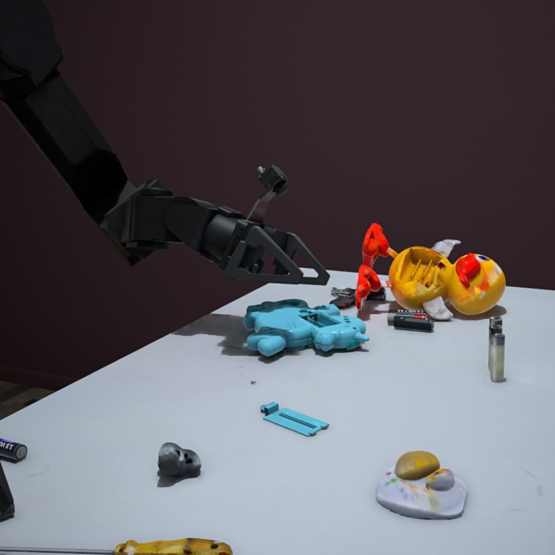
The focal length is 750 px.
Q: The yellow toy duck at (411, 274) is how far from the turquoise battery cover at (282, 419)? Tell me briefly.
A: It comes to 0.363 m.
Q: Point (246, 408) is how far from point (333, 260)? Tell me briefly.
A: It comes to 1.684 m.
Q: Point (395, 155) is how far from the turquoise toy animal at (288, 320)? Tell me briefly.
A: It comes to 1.405 m.
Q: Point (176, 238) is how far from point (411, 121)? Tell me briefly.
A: It comes to 1.402 m.
